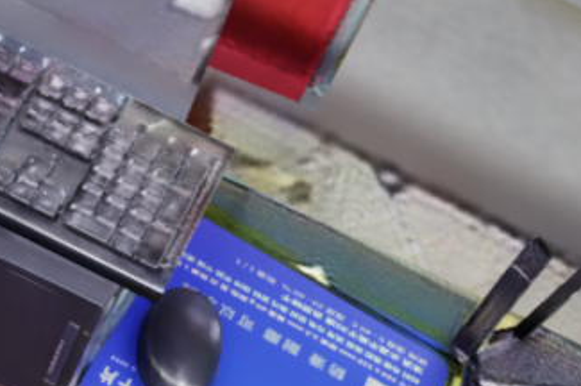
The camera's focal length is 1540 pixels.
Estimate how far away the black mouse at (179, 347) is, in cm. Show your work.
Physical size: about 6.7 cm
Endpoints: (137, 340), (221, 354)
Apparent size = sqrt((221 - 137)^2 + (354 - 340)^2) = 85 px
Distance from the camera = focal length * physical size / apparent size = 1540 * 6.7 / 85 = 121.4 cm
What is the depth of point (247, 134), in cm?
300.8
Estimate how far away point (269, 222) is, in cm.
135.2
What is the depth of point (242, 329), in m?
1.267
